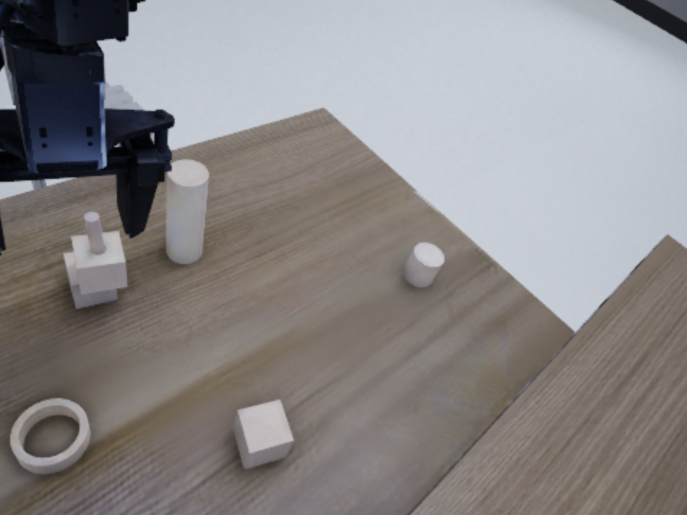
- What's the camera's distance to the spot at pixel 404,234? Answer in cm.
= 53.4
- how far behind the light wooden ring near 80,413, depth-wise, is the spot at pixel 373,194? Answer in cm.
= 23.4
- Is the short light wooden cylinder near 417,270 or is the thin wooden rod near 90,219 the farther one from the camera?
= short light wooden cylinder
